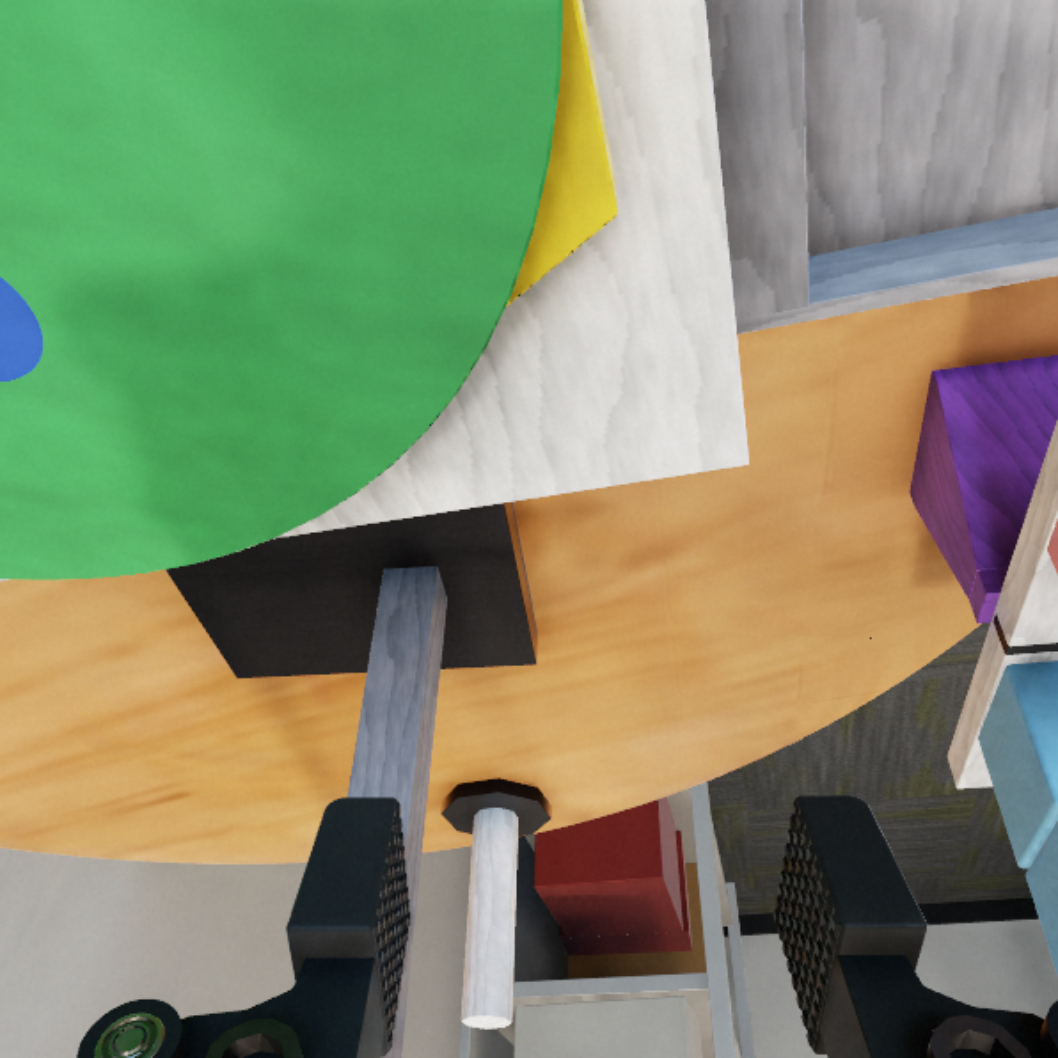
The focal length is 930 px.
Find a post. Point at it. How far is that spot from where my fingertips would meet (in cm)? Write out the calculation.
Where the fingertips would meet: pixel (595, 886), depth: about 9.8 cm
Post: pixel (487, 1007), depth: about 31.1 cm
Ahead = object depth - fingertip depth = 31.1 - 9.8 = 21.3 cm
Right of the fingertips: about -2.3 cm
Down from the fingertips: about 11.3 cm
Straight-line distance = sqrt(ahead^2 + right^2 + down^2) = sqrt(21.3^2 + (-2.3)^2 + 11.3^2) = 24.2 cm
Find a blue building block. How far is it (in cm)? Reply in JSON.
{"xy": [1053, 730], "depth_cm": 17.1}
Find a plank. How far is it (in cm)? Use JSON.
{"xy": [1025, 597], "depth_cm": 16.5}
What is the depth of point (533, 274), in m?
0.082
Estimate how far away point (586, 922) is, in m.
1.768
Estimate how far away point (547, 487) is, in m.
0.111
